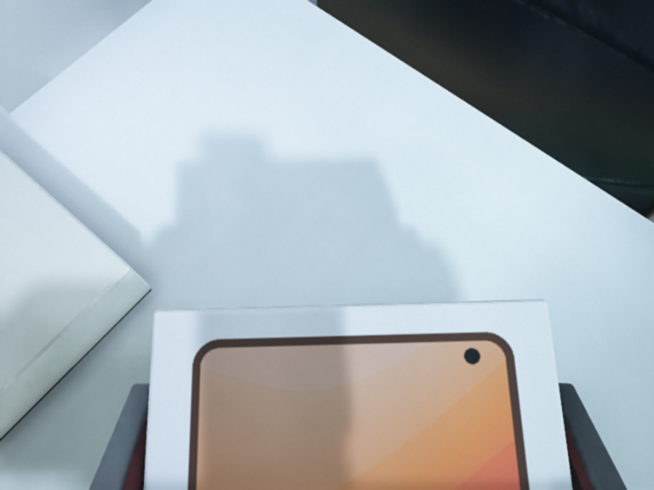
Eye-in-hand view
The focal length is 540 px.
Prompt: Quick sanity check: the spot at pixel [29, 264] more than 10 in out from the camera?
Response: No

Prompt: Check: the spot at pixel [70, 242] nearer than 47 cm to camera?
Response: Yes

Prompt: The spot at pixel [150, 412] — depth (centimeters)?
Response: Somewhere near 10.5 cm.

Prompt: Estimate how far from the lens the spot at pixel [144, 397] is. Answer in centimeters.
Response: About 11.8 cm from the camera.

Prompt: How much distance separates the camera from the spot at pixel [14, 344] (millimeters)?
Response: About 175 mm.

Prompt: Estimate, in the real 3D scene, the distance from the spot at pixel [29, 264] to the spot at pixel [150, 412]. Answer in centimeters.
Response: It's about 10.8 cm.

